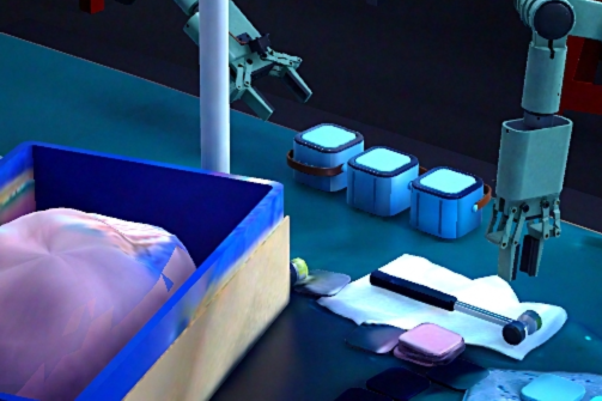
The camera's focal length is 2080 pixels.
The real width of the blue box at (444, 216) is about 0.4 feet.
